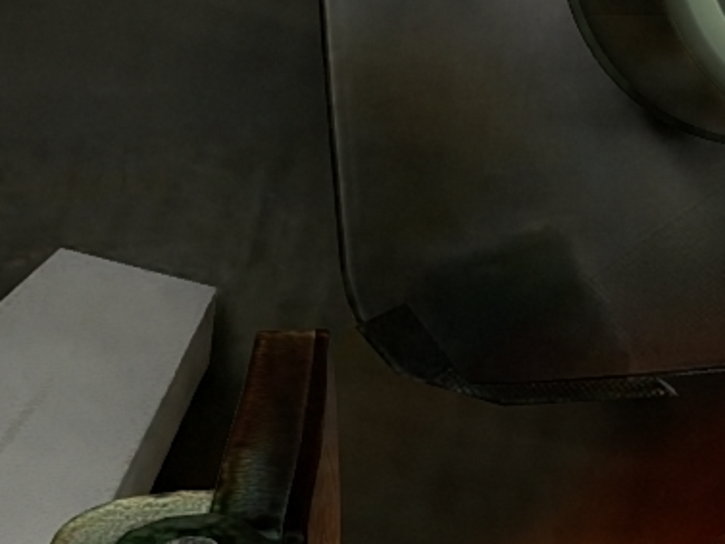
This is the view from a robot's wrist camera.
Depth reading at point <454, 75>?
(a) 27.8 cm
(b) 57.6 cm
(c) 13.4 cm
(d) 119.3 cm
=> (a)
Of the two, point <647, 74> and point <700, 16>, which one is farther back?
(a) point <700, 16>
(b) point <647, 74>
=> (b)
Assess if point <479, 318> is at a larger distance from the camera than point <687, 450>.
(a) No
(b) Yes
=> (a)
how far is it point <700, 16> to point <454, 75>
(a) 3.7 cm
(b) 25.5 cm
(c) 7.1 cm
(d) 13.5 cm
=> (c)
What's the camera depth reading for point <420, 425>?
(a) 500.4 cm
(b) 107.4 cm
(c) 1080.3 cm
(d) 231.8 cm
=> (b)
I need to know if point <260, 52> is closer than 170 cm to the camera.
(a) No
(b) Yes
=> (b)
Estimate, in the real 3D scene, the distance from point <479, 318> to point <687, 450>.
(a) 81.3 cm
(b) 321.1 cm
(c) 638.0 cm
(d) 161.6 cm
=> (a)
